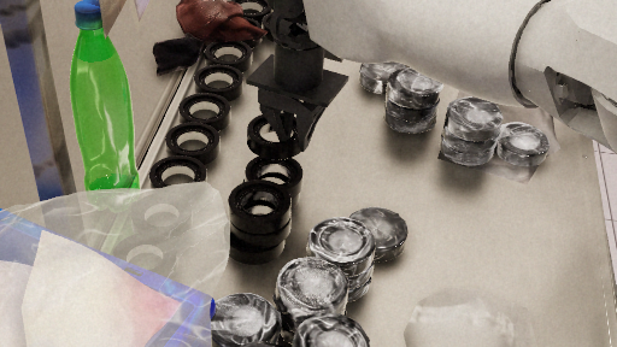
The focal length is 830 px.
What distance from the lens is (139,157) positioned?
43.84 inches

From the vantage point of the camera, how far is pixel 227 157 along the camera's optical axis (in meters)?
1.122

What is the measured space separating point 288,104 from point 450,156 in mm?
283

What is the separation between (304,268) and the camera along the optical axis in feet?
2.902

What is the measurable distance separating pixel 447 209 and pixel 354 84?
0.965ft

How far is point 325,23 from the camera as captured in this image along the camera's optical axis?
817 millimetres

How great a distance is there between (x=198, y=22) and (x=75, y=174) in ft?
1.239

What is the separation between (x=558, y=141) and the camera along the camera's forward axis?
1.186m

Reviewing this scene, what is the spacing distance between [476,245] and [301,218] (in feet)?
0.710

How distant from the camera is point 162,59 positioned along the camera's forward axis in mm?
1271

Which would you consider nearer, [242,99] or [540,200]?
[540,200]

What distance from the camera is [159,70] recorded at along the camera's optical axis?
1.258m

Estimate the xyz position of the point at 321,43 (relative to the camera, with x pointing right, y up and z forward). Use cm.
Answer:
(1.3, 13.2, 84.7)

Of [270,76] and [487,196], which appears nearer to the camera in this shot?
[270,76]

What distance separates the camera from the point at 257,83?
0.958m

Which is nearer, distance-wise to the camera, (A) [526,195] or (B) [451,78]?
(B) [451,78]

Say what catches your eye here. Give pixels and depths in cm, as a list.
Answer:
- green plastic bottle (104, 143): 94.7 cm
- black ring (200, 80): 122.8 cm

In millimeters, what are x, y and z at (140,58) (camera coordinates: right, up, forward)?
(-262, 179, 1297)
